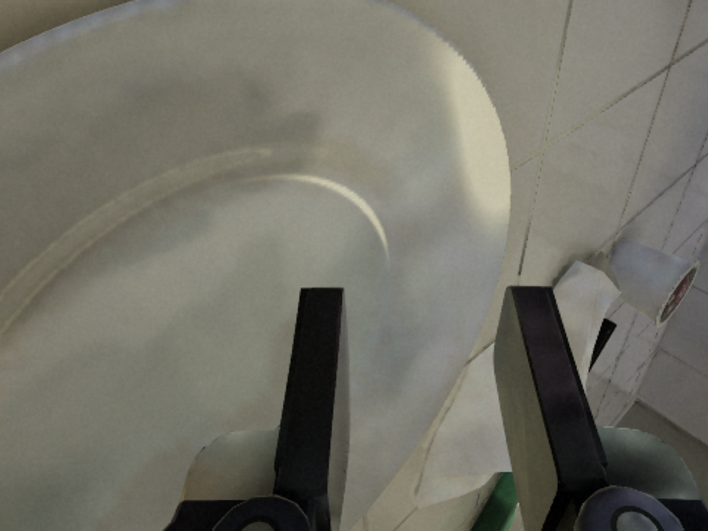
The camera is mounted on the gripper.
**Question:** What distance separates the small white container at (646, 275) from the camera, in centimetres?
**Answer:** 36

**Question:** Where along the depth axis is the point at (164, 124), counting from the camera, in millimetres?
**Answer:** 102

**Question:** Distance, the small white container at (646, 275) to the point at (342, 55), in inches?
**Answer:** 12

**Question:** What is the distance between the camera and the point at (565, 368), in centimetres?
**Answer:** 8

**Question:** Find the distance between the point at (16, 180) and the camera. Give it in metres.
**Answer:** 0.09

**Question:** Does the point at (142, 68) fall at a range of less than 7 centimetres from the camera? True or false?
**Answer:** False

